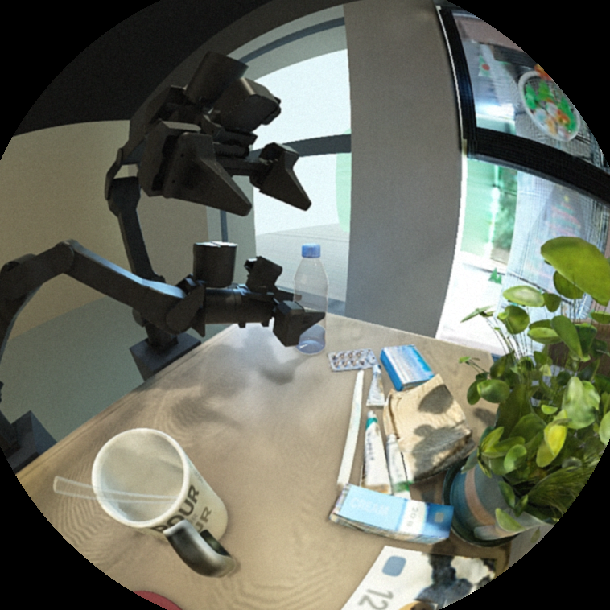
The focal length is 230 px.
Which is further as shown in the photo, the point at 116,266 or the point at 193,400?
the point at 193,400

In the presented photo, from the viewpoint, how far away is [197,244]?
29.6 cm

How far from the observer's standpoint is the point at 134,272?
0.379 meters

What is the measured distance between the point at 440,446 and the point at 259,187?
1.317 feet

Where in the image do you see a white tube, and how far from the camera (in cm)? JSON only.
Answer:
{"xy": [377, 474], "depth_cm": 21.8}

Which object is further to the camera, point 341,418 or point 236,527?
point 341,418

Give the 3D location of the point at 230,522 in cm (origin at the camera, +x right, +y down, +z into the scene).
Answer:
(-8.1, 24.0, 16.5)

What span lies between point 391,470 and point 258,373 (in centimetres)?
28.0

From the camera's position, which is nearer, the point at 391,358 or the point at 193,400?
the point at 193,400

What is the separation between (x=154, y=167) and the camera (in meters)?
0.127

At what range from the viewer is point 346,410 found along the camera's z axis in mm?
328

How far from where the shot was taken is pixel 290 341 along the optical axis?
1.099 ft

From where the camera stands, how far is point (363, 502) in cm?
16.4

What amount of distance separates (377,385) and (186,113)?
0.477m

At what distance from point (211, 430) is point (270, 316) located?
0.675ft

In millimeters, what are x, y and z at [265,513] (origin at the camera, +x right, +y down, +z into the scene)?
(-43, 232, 182)

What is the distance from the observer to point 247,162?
8.10 inches

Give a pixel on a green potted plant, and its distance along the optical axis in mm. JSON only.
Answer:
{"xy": [517, 449], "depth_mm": 82}

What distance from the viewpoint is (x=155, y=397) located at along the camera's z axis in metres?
0.325

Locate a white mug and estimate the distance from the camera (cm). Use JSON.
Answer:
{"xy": [152, 475], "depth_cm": 15.6}
